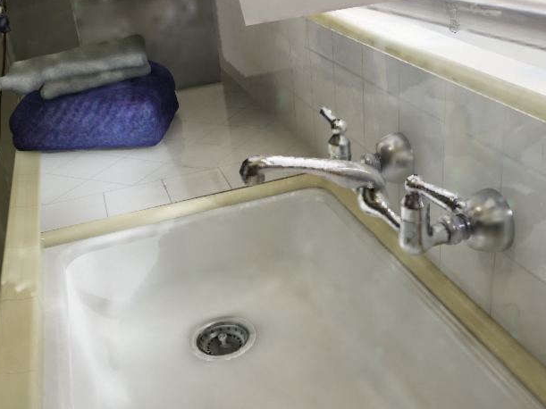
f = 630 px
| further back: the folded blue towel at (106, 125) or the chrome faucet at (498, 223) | the folded blue towel |
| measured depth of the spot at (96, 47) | 150 cm |
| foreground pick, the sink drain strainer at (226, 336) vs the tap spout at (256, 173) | the tap spout |
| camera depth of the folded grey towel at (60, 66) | 139 cm |
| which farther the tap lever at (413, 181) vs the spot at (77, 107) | the spot at (77, 107) |
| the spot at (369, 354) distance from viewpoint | 92 cm |
